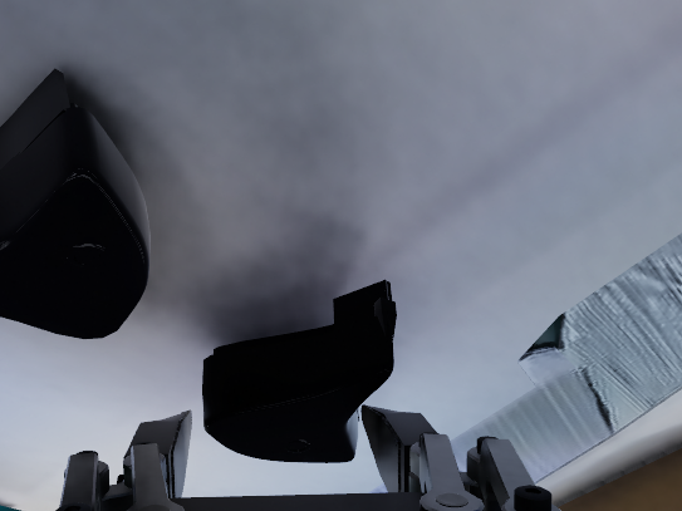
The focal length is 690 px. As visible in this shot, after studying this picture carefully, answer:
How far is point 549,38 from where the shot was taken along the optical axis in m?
0.196

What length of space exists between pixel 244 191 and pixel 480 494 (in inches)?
4.17

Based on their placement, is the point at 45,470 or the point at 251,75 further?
the point at 45,470

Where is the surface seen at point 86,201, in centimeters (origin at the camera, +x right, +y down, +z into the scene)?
(-5.9, -1.2, 15.5)

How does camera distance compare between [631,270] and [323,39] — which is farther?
[631,270]

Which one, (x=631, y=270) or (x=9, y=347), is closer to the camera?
(x=9, y=347)

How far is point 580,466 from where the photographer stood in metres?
0.401

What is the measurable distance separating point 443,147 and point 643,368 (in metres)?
0.188

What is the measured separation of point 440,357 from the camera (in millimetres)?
292

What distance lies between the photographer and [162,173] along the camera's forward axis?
0.638ft

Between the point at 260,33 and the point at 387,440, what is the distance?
0.365ft

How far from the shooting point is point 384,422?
19.3cm

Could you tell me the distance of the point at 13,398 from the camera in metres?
0.247

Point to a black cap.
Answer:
(290, 374)

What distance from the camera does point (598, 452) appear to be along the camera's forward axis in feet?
1.290

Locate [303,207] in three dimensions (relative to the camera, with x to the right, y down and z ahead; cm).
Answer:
(-1.2, -1.5, 21.6)

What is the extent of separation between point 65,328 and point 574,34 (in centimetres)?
15.9

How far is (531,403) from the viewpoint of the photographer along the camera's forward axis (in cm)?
34.0
